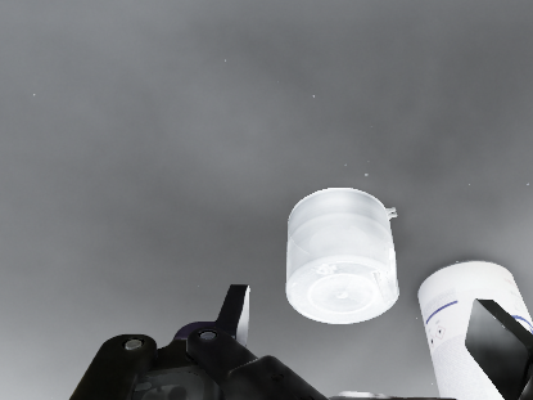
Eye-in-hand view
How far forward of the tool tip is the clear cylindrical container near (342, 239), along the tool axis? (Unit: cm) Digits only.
2.9

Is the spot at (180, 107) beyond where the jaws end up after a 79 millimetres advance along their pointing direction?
No.

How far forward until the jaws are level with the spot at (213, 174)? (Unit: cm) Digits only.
6.1

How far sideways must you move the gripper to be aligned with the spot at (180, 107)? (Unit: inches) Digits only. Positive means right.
-3.1

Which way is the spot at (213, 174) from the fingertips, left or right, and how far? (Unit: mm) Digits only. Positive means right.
-68

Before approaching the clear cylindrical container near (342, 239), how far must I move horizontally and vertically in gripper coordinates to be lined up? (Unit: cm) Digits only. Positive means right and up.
(-0.1, 1.7)

